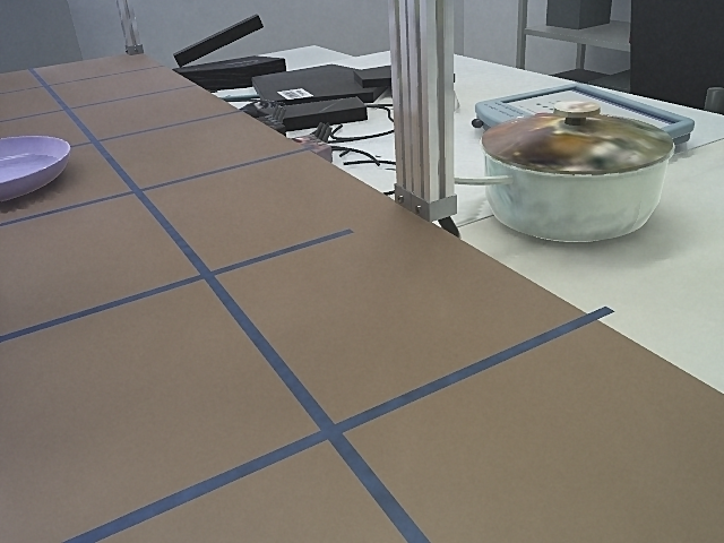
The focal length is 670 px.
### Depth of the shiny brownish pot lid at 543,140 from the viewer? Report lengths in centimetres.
74.1 cm.

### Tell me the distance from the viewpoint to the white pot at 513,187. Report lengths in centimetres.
74.2 cm.

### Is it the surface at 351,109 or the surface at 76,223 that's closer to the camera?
The surface at 76,223.

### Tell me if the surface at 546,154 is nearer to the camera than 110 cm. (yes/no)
Yes.

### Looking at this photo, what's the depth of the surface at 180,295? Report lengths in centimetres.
57.2 cm.

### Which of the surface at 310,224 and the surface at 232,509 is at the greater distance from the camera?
The surface at 310,224.

